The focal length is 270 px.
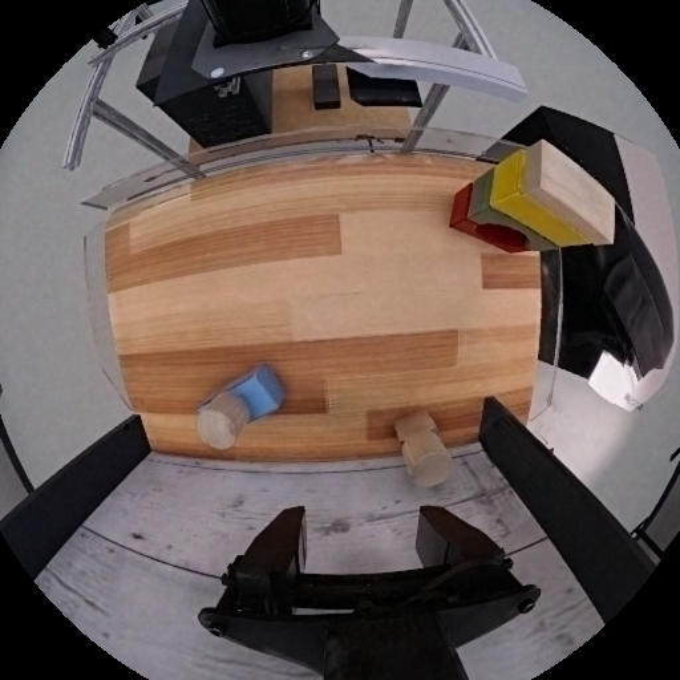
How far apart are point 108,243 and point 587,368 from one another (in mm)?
584

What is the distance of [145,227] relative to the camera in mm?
175

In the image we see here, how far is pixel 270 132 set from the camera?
45.1 centimetres

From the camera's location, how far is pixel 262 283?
0.186 meters

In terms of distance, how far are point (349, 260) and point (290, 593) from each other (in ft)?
0.611

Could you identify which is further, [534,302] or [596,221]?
[534,302]

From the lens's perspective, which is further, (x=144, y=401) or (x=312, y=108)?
(x=312, y=108)

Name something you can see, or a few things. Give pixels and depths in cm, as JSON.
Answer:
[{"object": "green arch block", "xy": [534, 242], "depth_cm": 13.5}, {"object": "red block", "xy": [461, 205], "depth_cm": 15.7}, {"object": "rectangular wooden block", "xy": [554, 193], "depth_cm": 7.8}, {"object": "yellow rectangular block", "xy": [511, 199], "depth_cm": 10.2}, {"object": "blue block", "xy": [262, 385], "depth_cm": 17.2}, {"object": "natural wood cube", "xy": [417, 421], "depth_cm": 19.3}]

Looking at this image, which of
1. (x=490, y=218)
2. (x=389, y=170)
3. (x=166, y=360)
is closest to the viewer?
(x=490, y=218)

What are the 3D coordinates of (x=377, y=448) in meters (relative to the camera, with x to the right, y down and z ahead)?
(0.032, 0.092, 0.214)

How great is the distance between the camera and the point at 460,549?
6.3 centimetres

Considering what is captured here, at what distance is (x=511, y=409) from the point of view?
20.8 cm

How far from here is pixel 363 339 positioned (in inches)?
7.67

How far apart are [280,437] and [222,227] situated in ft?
0.572

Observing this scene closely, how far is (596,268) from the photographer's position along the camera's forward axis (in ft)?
0.654

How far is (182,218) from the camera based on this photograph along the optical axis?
17.5 cm

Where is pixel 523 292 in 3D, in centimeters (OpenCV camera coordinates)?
(15.5, -4.0, 18.7)

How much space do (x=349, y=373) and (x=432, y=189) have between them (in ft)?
0.506
